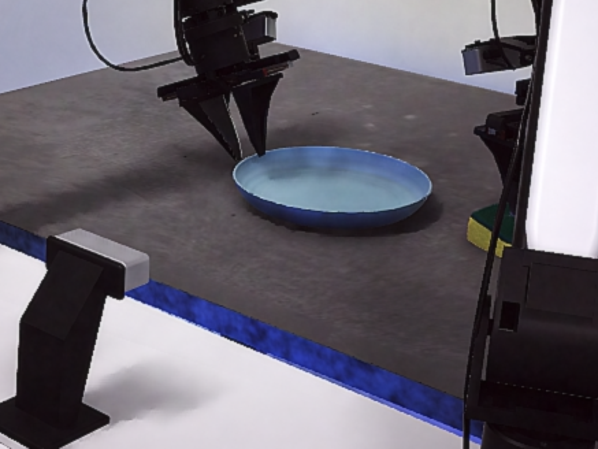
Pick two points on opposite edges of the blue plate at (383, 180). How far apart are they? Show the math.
Actual size ≈ 19.8 cm
Edges: (238, 188), (432, 188)
Size in pixels = 432 - 238 = 194 px
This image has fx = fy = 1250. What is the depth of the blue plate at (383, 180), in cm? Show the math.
Depth = focal length * actual size / size in pixels = 1250 * 19.8 / 194 = 127.6 cm
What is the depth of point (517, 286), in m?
0.685
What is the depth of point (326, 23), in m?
1.839
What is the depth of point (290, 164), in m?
1.322
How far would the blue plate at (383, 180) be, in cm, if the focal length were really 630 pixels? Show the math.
Depth = focal length * actual size / size in pixels = 630 * 19.8 / 194 = 64.3 cm
